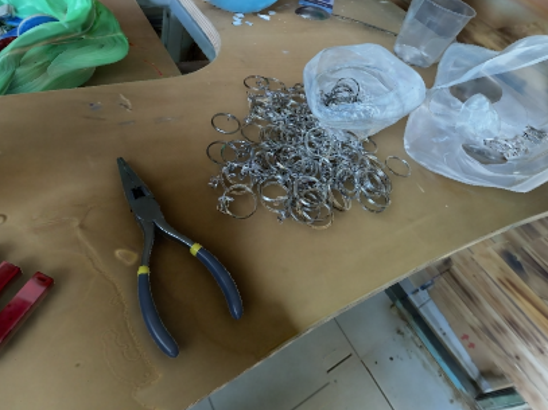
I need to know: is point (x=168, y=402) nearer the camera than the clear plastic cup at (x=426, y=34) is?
Yes
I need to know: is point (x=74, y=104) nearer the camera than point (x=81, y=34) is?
Yes
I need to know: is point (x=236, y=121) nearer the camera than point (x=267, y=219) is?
No
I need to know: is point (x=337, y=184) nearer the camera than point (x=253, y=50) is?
Yes
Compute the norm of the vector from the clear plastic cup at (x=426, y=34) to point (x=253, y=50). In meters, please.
0.228 m
